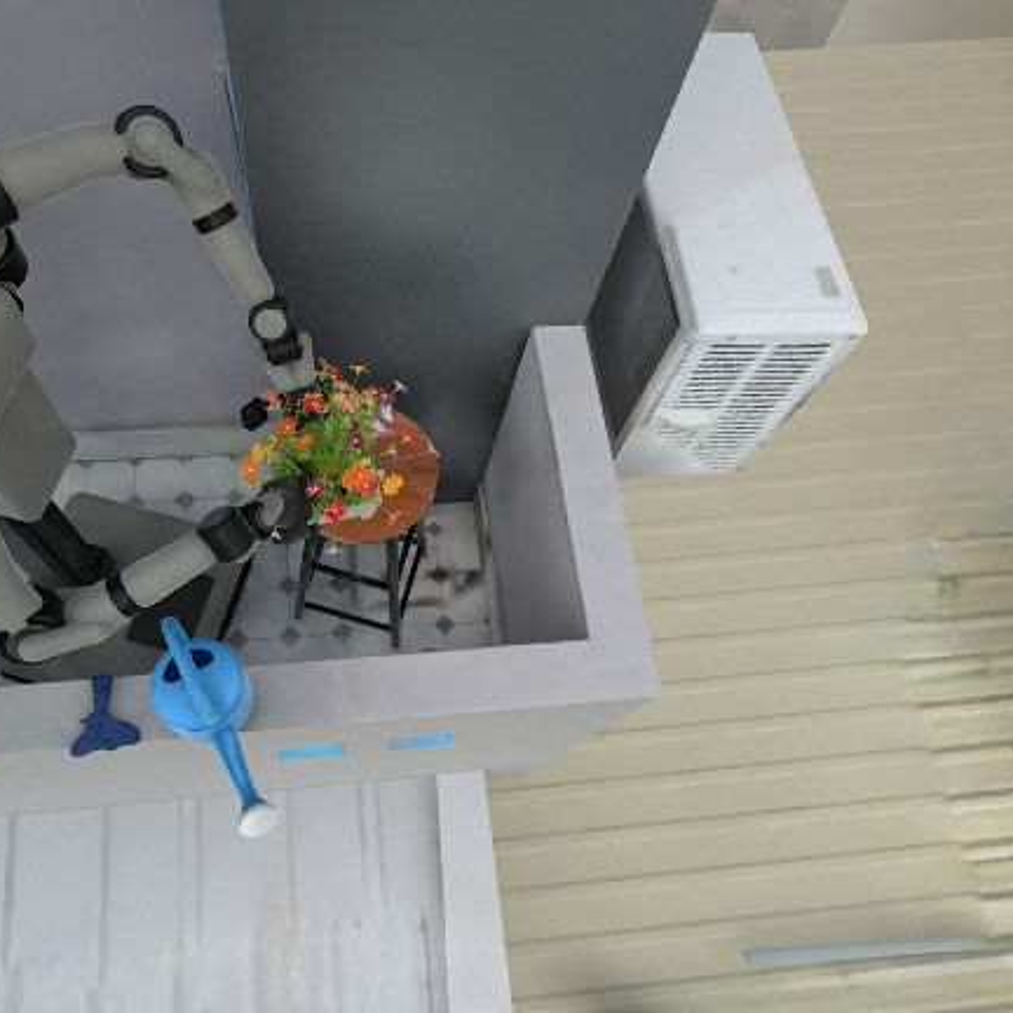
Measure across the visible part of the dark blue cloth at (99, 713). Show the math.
True span ≈ 12.1 cm
Edge pixels: (91, 673), (107, 750)
Apparent span = √((107 − 91)² + (750 − 673)²) = 79 px
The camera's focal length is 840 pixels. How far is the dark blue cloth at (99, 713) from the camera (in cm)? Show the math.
Depth = focal length × true span / apparent span = 840 × 12.1 / 79 = 128.7 cm
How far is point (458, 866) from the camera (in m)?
2.071
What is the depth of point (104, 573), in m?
1.968
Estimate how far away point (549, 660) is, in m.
1.364
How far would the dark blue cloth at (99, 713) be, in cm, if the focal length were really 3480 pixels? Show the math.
Depth = focal length × true span / apparent span = 3480 × 12.1 / 79 = 533.0 cm
